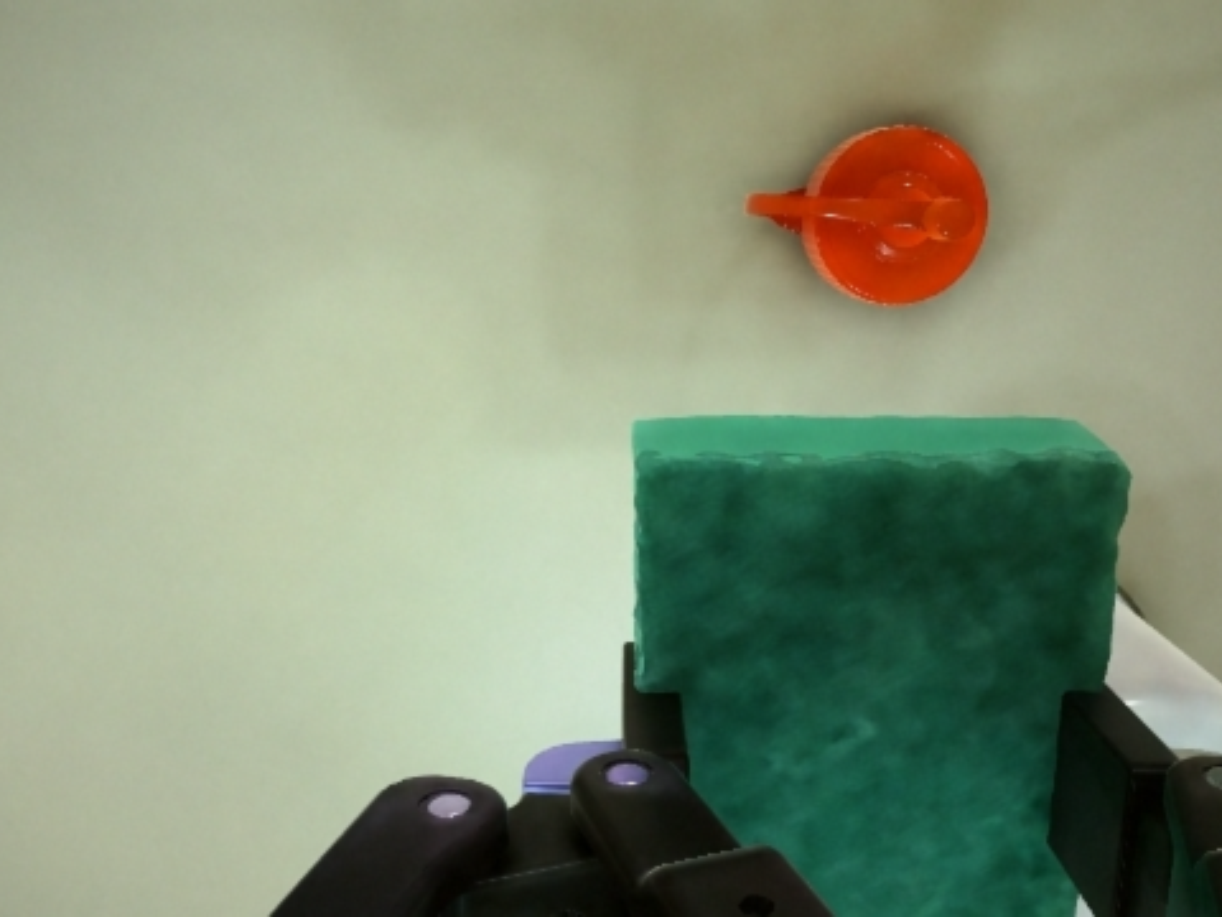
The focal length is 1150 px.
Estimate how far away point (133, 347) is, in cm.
29.3
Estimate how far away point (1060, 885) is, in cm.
15.3
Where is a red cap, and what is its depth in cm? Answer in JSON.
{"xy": [920, 184], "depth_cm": 26.7}
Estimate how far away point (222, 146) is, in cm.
28.3
